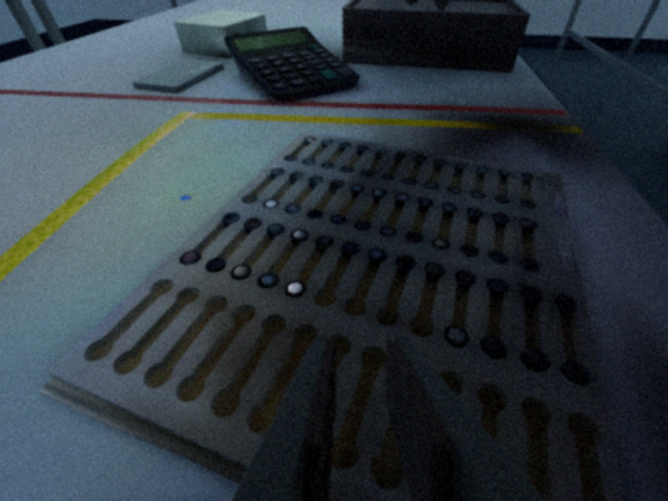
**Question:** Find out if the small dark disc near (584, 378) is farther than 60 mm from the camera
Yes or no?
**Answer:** yes

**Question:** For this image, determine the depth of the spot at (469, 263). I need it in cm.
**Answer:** 17.5 cm

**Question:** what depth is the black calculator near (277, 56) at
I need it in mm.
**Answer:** 405 mm

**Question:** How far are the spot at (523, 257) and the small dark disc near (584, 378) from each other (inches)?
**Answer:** 2.7 in

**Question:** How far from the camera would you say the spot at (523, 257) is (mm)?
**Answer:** 177 mm

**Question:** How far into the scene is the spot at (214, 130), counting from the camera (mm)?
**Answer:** 315 mm

